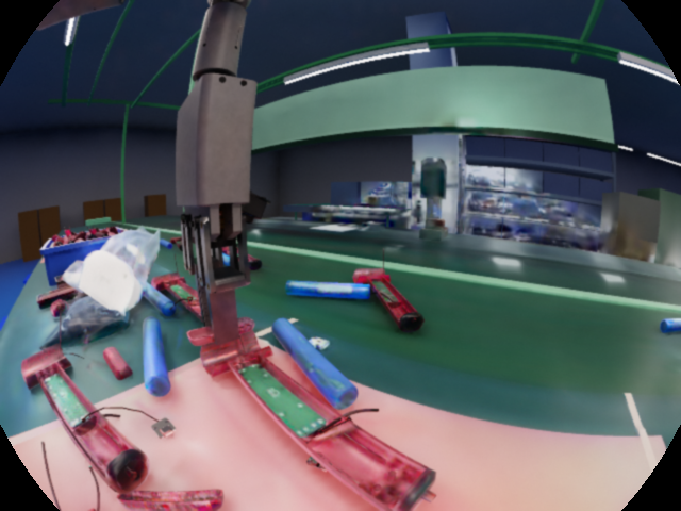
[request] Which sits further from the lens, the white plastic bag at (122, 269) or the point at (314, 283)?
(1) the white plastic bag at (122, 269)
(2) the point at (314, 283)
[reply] (2) the point at (314, 283)
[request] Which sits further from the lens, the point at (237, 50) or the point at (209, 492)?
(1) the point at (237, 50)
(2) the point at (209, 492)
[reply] (1) the point at (237, 50)
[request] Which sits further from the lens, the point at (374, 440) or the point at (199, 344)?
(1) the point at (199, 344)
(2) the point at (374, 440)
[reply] (1) the point at (199, 344)
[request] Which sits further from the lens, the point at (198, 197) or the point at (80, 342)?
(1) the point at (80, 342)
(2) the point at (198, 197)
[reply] (1) the point at (80, 342)
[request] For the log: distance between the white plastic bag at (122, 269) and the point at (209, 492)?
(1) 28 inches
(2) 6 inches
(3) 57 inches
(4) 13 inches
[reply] (4) 13 inches
